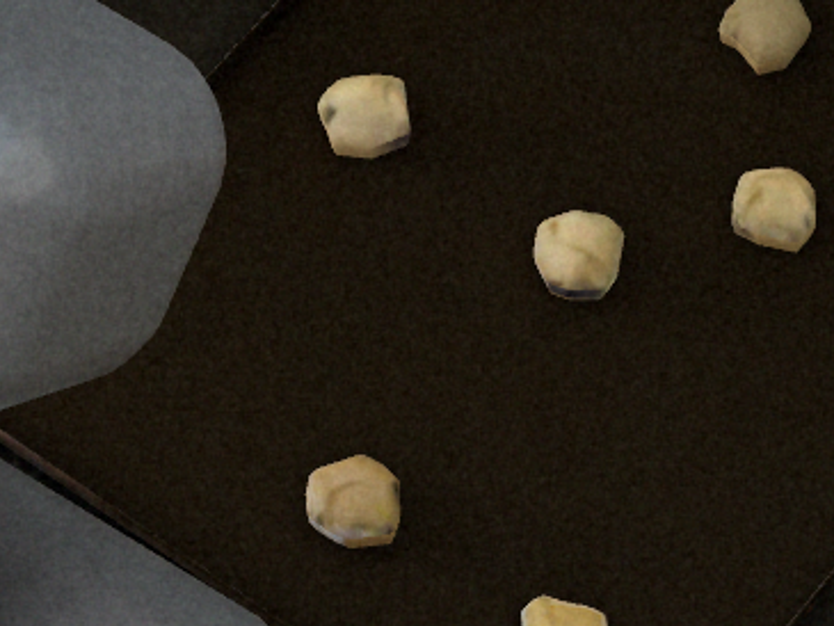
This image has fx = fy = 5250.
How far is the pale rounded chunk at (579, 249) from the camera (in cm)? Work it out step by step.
True span ≈ 4.1 cm
Edges: (579, 210), (579, 299)
Span in the image = 299 - 210 = 89 px
Distance from the camera = focal length · true span / span in the image = 5250 · 4.1 / 89 = 241.9 cm
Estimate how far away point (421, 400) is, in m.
2.365
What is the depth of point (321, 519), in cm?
231.8
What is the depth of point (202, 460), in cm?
234.9
